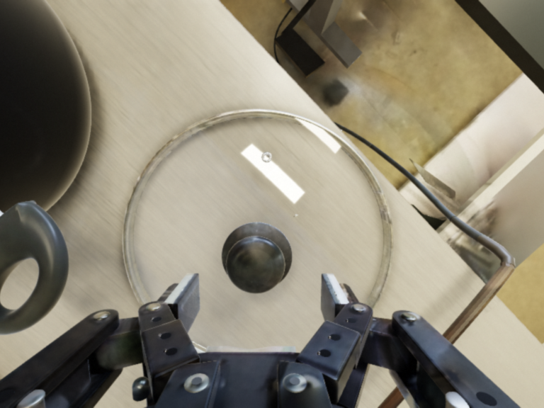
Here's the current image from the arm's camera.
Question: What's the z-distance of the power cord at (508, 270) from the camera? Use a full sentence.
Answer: The scene depth at the power cord at (508, 270) is 0.231 meters.

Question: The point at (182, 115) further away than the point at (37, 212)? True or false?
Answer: True.

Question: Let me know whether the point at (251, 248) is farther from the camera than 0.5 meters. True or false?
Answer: False.

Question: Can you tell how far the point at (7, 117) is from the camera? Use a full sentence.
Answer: Along the camera's viewing axis, the point at (7, 117) is 0.157 meters out.

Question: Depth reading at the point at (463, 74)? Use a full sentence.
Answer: Seen from the camera, the point at (463, 74) lies at a depth of 1.135 meters.

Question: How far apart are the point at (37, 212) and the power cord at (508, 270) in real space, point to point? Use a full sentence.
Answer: From the point at (37, 212) to the power cord at (508, 270) it is 0.341 meters.

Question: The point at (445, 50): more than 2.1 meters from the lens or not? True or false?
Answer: False.

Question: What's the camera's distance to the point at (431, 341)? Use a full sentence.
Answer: Seen from the camera, the point at (431, 341) lies at a depth of 0.096 meters.

